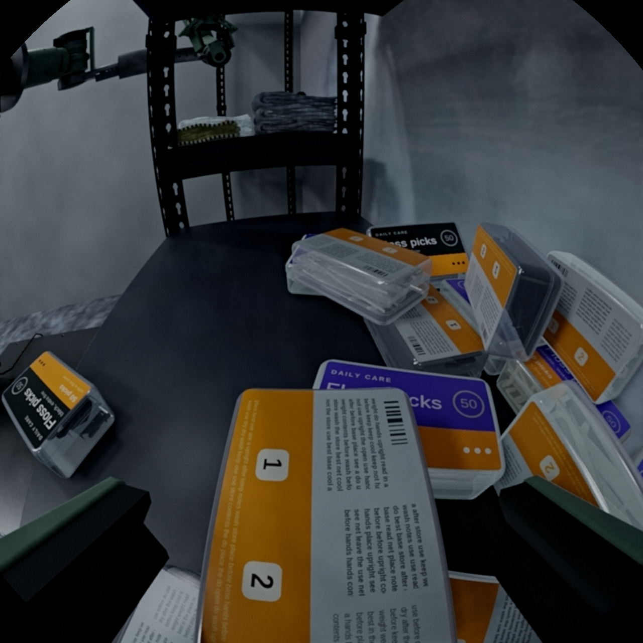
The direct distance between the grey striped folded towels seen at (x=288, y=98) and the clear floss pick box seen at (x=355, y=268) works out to 431 millimetres.
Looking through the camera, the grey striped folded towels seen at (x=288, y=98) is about 383 millimetres away.
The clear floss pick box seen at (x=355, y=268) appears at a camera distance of 159 millimetres.
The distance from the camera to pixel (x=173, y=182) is 409 millimetres.
